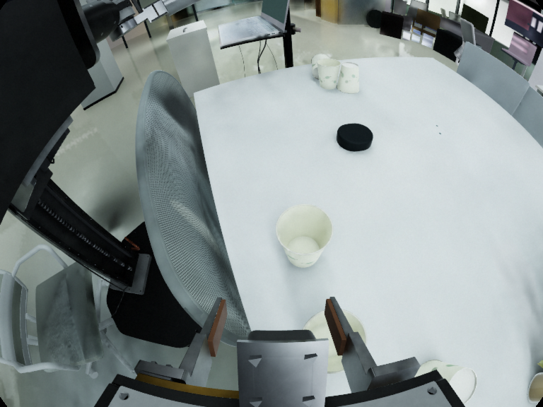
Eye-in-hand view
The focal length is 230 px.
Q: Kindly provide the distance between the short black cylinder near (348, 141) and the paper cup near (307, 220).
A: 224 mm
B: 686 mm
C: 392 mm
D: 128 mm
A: A
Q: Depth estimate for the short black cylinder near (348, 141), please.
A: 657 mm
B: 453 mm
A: B
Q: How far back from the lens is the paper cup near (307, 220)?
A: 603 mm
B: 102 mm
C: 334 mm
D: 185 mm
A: C
